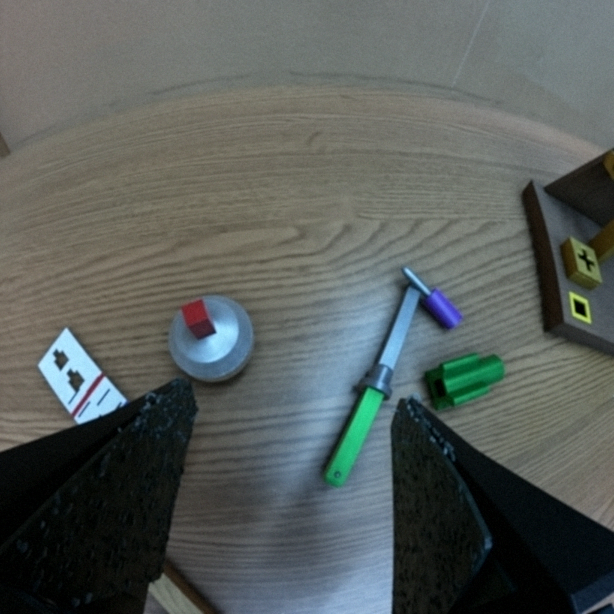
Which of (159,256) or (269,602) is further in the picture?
(159,256)

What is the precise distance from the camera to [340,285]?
0.653ft

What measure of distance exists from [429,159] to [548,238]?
13.9 cm

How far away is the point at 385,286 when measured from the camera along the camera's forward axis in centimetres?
20.1

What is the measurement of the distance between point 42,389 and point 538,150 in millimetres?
623

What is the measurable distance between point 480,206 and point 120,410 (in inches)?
11.90

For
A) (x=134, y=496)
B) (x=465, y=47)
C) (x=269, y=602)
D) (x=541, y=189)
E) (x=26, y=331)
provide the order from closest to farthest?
(x=134, y=496), (x=269, y=602), (x=26, y=331), (x=541, y=189), (x=465, y=47)

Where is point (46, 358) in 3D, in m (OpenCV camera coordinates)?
(-0.179, 0.036, 0.155)

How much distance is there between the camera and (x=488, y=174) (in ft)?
0.89

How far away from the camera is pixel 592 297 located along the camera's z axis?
0.19 m

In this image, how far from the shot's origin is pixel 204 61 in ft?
0.87

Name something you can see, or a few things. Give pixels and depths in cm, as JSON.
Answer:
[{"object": "white rectangular card", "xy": [99, 403], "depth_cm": 14.9}, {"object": "silver stepped disc", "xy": [225, 336], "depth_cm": 13.9}, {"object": "green finned cylinder", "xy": [467, 371], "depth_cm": 15.7}]

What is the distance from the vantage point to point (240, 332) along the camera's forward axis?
0.14 metres

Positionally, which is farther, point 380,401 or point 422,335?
point 422,335

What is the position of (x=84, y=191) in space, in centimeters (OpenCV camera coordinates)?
(-21.2, -11.0, 22.5)

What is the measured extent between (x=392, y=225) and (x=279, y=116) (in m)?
0.18

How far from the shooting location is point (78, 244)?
200mm

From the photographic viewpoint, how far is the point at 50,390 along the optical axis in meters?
0.15
